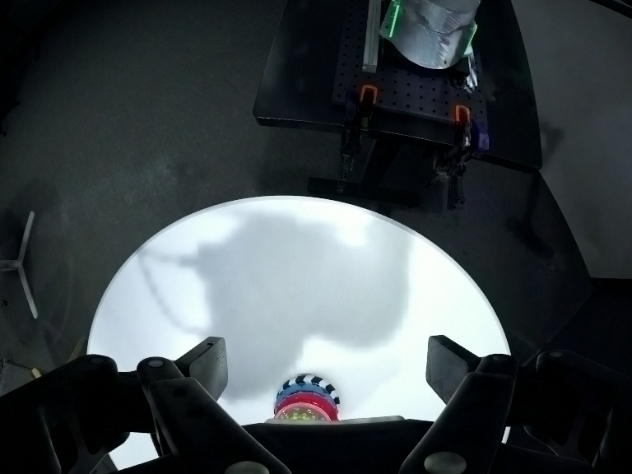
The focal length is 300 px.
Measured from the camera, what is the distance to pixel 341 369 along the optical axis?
1.475 ft

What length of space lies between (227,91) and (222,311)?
5.350 feet

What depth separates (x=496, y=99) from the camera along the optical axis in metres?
0.498

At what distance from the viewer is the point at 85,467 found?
42 mm

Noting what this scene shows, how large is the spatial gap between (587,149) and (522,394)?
1.765 meters

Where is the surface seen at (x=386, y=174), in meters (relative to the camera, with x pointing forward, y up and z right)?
(1.562, 0.338, 0.383)

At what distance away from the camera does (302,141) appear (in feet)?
5.256

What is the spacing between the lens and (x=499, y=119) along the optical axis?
49.4 centimetres

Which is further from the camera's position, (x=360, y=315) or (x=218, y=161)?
(x=218, y=161)

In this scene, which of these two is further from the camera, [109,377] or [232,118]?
[232,118]

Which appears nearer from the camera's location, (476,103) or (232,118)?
(476,103)

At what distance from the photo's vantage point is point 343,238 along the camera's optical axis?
468 millimetres

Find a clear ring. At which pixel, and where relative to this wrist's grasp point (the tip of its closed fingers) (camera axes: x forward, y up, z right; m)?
(291,408), offset (0.226, -0.178, -0.037)

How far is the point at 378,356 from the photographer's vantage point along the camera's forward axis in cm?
44.8

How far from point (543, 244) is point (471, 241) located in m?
0.550

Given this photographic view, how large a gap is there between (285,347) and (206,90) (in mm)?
1776

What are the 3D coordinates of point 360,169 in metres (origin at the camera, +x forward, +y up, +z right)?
(1.572, 0.368, 0.243)

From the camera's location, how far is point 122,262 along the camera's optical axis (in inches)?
62.81
